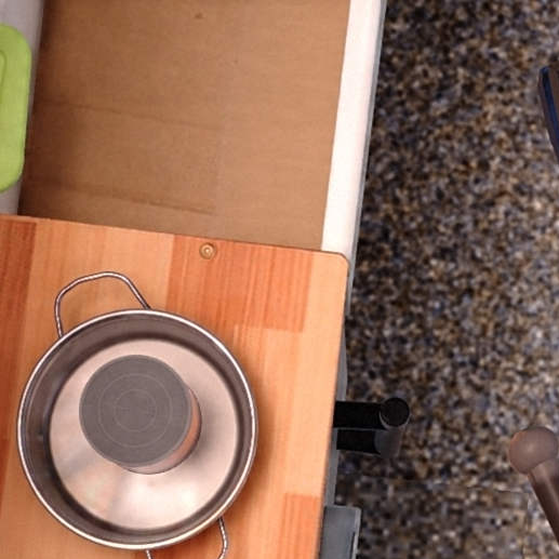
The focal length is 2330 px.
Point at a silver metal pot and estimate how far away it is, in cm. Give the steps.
Pixel: (170, 514)
Edge pixels: (98, 544), (180, 315)
Span in pixels = √((180 - 98)² + (544 - 315)²) = 243 px
Real span ≈ 9.9 cm
Depth = focal length · real span / span in pixels = 2330 · 9.9 / 243 = 94.9 cm
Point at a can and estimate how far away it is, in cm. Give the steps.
Pixel: (118, 416)
Edge pixels: (100, 455), (179, 376)
Span in pixels = √((179 - 100)² + (455 - 376)²) = 112 px
Real span ≈ 4.4 cm
Depth = focal length · real span / span in pixels = 2330 · 4.4 / 112 = 91.5 cm
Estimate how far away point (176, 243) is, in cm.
99.1
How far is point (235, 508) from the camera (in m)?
0.98
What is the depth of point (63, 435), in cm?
97.8
